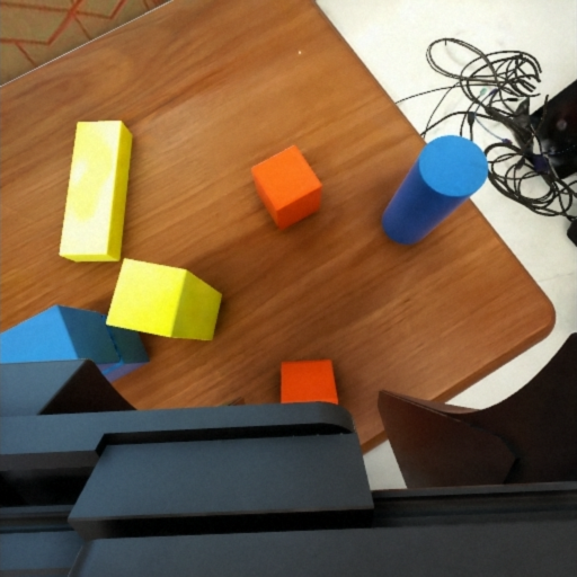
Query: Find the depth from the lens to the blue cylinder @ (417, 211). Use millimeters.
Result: 149 mm.
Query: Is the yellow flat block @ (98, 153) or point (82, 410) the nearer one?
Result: Point (82, 410).
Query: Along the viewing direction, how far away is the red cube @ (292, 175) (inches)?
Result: 6.6 in.
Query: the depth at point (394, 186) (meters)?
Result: 0.197 m.
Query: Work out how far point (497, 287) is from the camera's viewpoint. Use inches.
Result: 7.2 in.
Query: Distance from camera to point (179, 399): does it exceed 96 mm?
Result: Yes.
